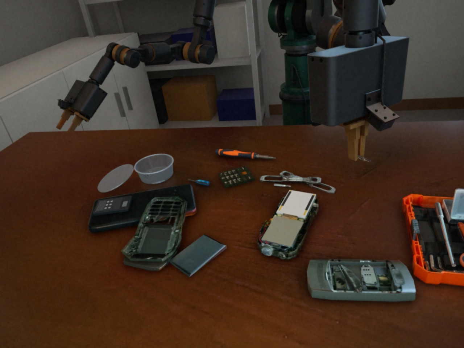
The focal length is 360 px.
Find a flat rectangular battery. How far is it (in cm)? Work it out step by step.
Location: (204, 243)
Edge pixels: (178, 269), (216, 240)
Apparent size = √((216 − 178)² + (269 − 240)²) = 48 px
Real size ≈ 6.4 cm
Depth = focal length × real size / apparent size = 360 × 6.4 / 48 = 48.0 cm
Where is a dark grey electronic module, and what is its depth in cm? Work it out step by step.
Location: (118, 202)
Edge pixels: (94, 208), (130, 203)
Apparent size = √((130 − 94)² + (208 − 203)²) = 36 px
Real size ≈ 5.6 cm
Depth = focal length × real size / apparent size = 360 × 5.6 / 36 = 56.0 cm
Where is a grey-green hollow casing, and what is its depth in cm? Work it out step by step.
Location: (381, 285)
Edge pixels: (307, 278), (413, 281)
Apparent size = √((413 − 307)² + (281 − 278)²) = 106 px
Real size ≈ 10.9 cm
Depth = focal length × real size / apparent size = 360 × 10.9 / 106 = 37.0 cm
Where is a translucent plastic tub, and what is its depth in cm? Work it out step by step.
Location: (165, 169)
Edge pixels: (137, 172), (172, 165)
Apparent size = √((172 − 137)² + (172 − 165)²) = 36 px
Real size ≈ 6.2 cm
Depth = focal length × real size / apparent size = 360 × 6.2 / 36 = 62.0 cm
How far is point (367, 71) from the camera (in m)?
0.458
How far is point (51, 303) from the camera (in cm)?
43.3
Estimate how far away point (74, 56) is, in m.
1.805
